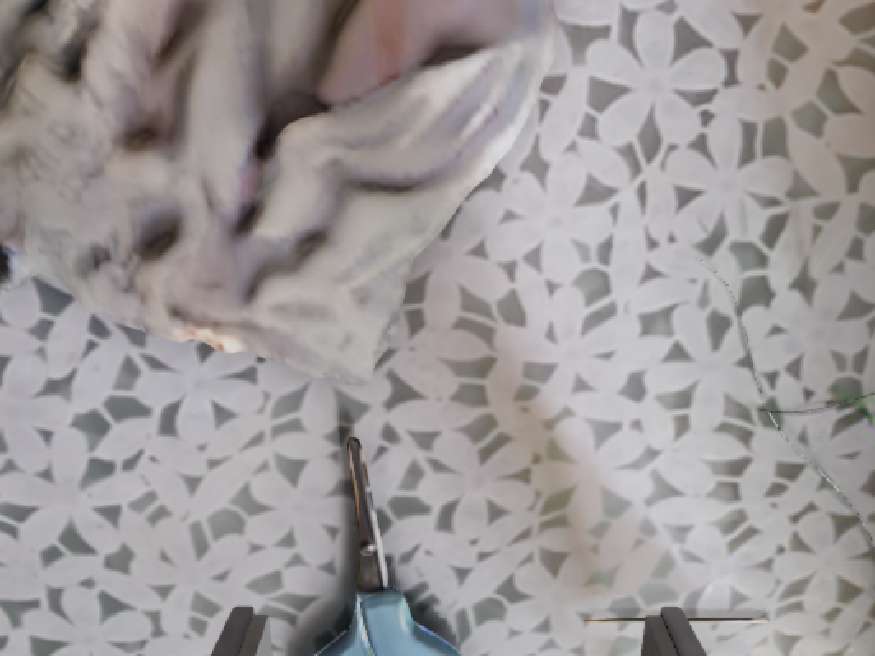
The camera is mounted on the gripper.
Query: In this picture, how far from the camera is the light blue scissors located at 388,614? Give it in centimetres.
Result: 18.3 centimeters
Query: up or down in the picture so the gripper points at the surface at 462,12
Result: up
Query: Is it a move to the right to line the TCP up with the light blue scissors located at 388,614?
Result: no
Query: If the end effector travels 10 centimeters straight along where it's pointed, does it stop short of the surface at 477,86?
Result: no
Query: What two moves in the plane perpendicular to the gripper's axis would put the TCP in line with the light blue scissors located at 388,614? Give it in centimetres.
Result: 1.8 centimeters left and 3.3 centimeters down
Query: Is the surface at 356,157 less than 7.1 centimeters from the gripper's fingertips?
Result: no
